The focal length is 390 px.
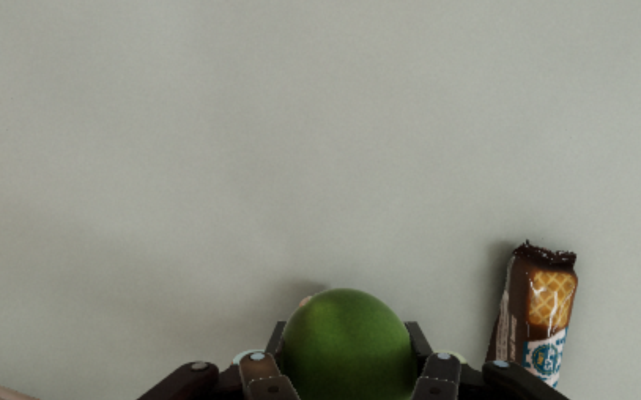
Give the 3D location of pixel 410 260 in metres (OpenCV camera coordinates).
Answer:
(0.047, 0.032, 0.196)

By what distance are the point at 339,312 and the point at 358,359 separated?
19 millimetres

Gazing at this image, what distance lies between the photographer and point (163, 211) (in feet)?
0.647

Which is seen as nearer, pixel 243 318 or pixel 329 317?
pixel 329 317

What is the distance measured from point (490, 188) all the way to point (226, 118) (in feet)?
0.445

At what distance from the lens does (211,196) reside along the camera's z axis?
0.644ft

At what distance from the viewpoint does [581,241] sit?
0.193 meters

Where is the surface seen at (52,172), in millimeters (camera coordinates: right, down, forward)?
(-130, -12, 197)

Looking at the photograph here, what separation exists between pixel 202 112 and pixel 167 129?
1.9 centimetres

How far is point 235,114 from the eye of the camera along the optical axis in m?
0.194

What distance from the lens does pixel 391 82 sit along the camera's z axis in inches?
7.52

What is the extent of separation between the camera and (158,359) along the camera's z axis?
0.202m

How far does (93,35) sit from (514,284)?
0.232m

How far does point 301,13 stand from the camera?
0.190 m

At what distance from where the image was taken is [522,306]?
17.5 centimetres

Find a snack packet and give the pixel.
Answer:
[522,328]

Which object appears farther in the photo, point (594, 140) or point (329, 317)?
point (594, 140)
